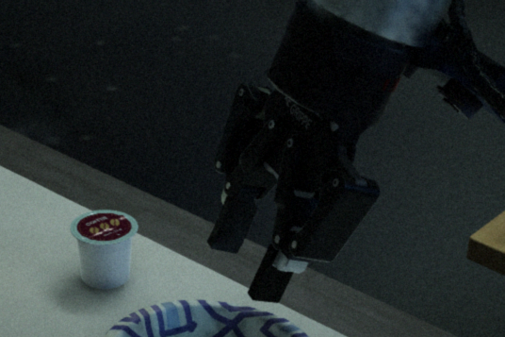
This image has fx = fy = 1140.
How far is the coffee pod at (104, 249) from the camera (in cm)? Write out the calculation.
True size: about 6.2 cm
Endpoints: (104, 209), (104, 288)
Size in the image = 288 - 209 = 79 px
Depth = focal length * true size / size in the image = 1140 * 6.2 / 79 = 89.5 cm
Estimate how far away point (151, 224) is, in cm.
265.0
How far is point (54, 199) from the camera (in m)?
0.990
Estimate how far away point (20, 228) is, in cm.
94.7
